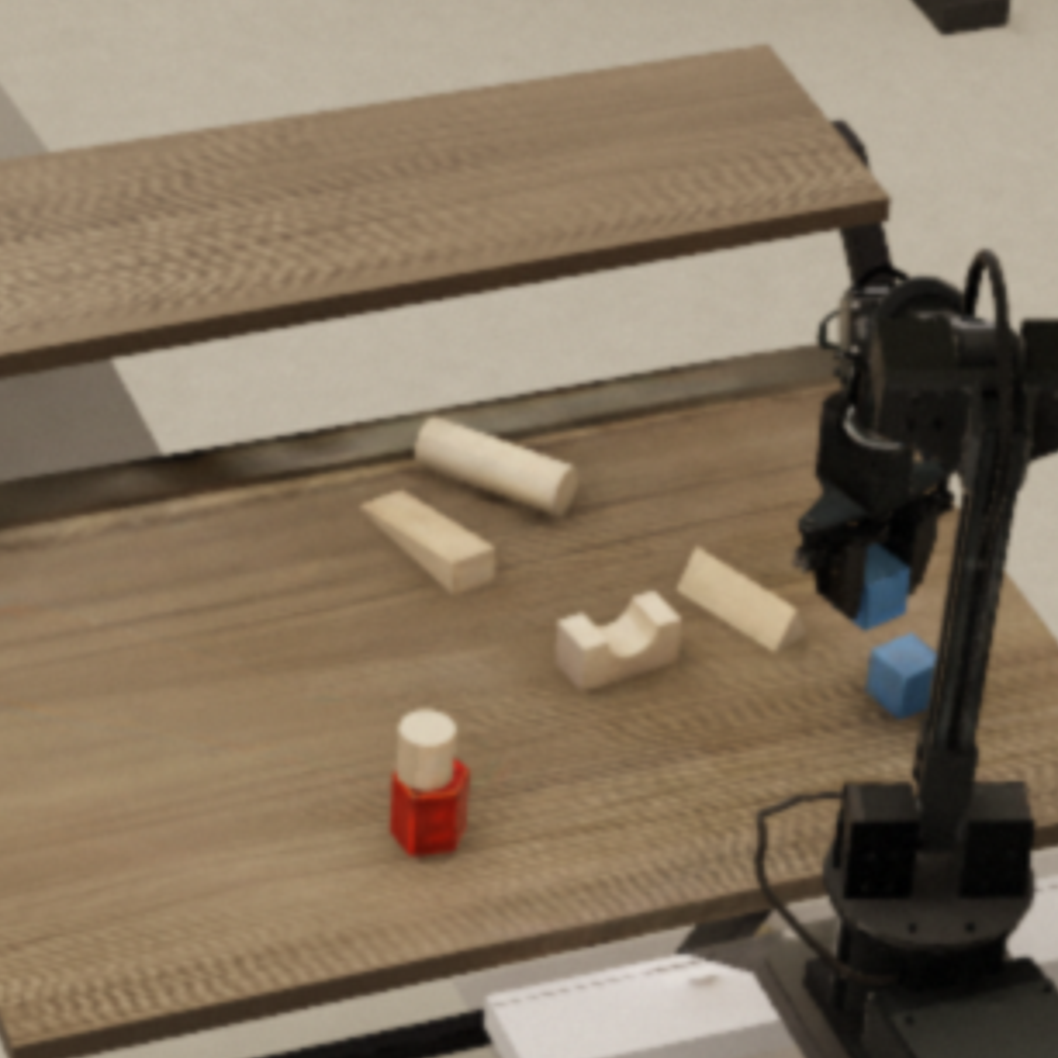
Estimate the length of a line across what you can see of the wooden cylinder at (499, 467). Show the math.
Real size ≈ 9.4 cm
Edge pixels: (418, 437), (573, 494)
Size in the image = sqrt((573 - 418)^2 + (494 - 437)^2) = 165 px
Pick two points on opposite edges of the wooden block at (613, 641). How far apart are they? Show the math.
Real size ≈ 7.2 cm
Edge pixels: (553, 661), (680, 621)
Size in the image = sqrt((680 - 553)^2 + (661 - 621)^2) = 133 px
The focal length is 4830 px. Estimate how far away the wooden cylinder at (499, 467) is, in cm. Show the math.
Distance = focal length * real size / size in the image = 4830 * 9.4 / 165 = 275.2 cm
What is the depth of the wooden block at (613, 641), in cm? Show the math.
Distance = focal length * real size / size in the image = 4830 * 7.2 / 133 = 261.5 cm
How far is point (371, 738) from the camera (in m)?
2.555
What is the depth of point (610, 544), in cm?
270.3
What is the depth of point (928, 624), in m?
2.664
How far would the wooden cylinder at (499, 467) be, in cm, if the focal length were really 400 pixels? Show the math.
Distance = focal length * real size / size in the image = 400 * 9.4 / 165 = 22.8 cm
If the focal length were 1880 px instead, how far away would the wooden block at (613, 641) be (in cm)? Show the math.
Distance = focal length * real size / size in the image = 1880 * 7.2 / 133 = 101.8 cm
